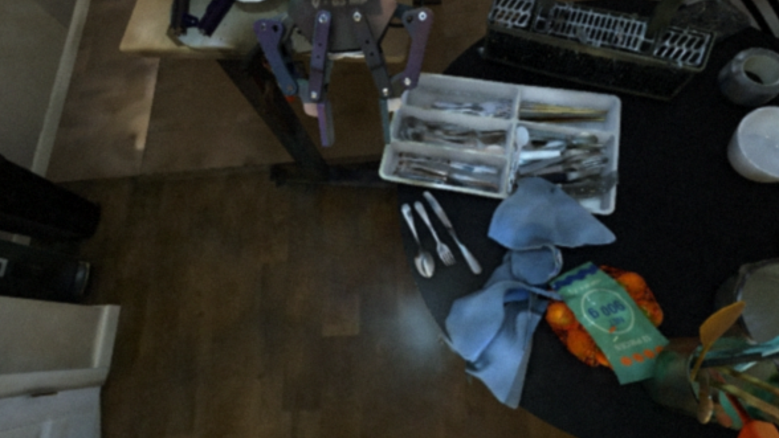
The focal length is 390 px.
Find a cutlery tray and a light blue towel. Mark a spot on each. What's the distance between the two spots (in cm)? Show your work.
Cutlery tray: at (604, 134), depth: about 85.9 cm
Light blue towel: at (504, 355), depth: about 75.8 cm
Offset in the image plane: about 51.4 cm
Depth offset = 85.9 - 75.8 = 10.1 cm
Total distance = sqrt(offset in the image plane^2 + depth offset^2) = sqrt(51.4^2 + 10.1^2) = 52.4 cm
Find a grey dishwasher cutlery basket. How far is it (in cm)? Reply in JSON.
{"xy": [539, 25], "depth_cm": 90.6}
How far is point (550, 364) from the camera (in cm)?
76.7
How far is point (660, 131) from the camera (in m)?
0.895
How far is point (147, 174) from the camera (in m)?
1.838
